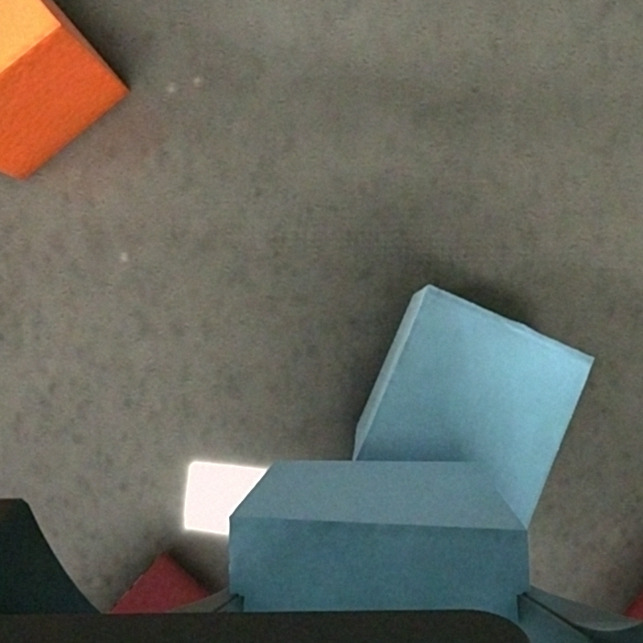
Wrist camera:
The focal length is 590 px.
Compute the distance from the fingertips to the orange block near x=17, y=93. 0.202 m
